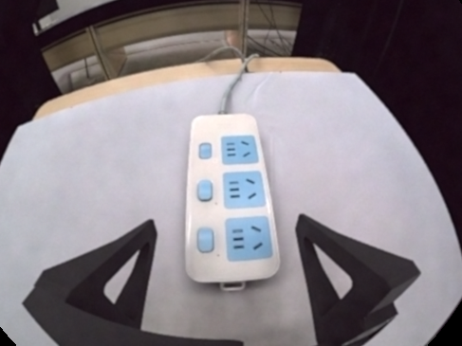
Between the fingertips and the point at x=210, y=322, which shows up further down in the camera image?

the point at x=210, y=322

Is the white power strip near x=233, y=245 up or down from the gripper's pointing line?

down

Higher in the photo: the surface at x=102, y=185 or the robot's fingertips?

the surface at x=102, y=185

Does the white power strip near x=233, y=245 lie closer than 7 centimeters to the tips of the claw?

yes

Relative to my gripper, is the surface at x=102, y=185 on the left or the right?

left

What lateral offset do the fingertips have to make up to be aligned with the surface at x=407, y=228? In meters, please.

0.228 to the right

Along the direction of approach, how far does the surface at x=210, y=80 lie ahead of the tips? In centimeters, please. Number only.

24.9

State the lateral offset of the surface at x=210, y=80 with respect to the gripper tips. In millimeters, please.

24 to the left

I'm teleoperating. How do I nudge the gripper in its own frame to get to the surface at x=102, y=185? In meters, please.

0.143 to the left / 0.027 down / 0.081 forward

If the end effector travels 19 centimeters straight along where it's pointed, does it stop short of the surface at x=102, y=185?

no

